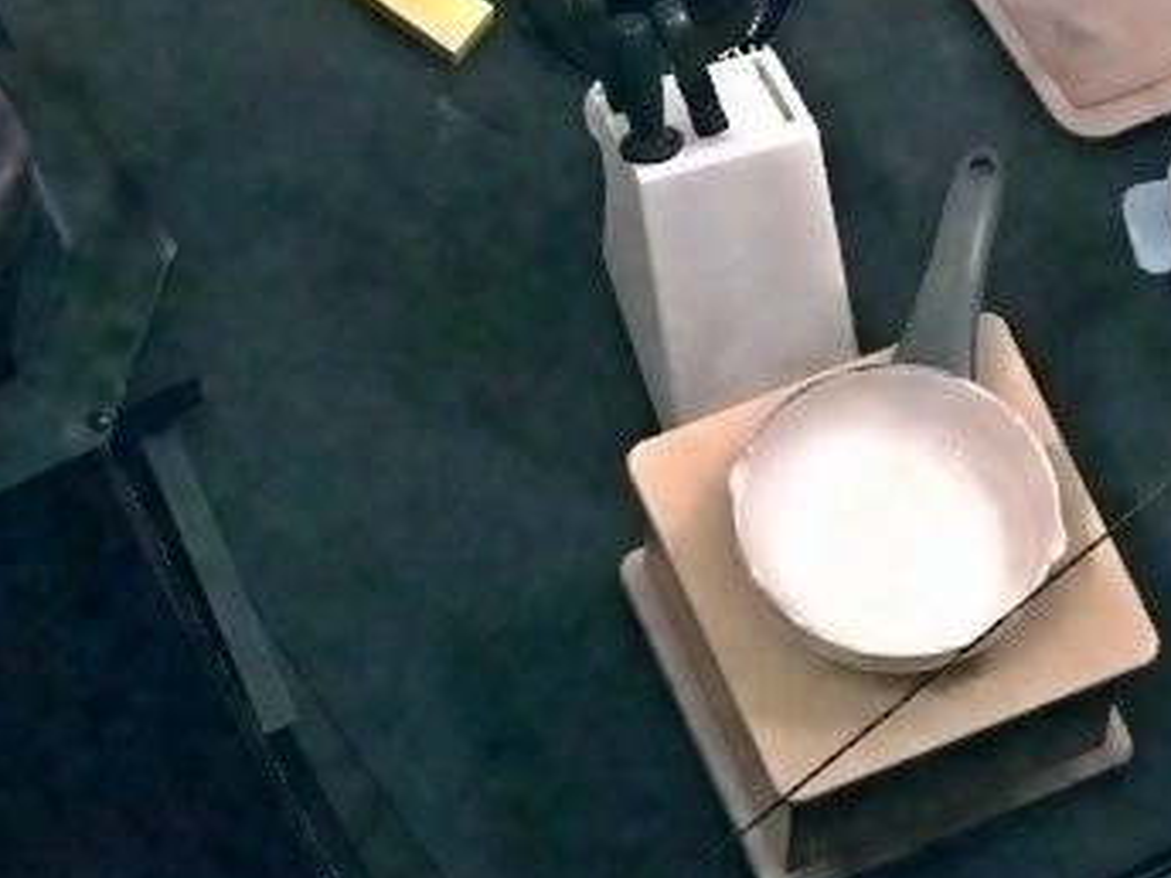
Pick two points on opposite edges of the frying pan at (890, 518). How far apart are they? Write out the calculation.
Actual size ≈ 9.4 cm
Edges: (858, 366), (1061, 521)
Size in pixels = √((1061 - 858)² + (521 - 366)²) = 255 px
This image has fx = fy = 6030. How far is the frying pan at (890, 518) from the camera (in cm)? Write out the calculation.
Distance from the camera = focal length × actual size / size in pixels = 6030 × 9.4 / 255 = 222.3 cm
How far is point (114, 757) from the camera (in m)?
2.236
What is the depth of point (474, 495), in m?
2.287
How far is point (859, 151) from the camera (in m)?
2.358
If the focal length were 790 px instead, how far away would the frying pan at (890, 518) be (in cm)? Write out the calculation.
Distance from the camera = focal length × actual size / size in pixels = 790 × 9.4 / 255 = 29.1 cm
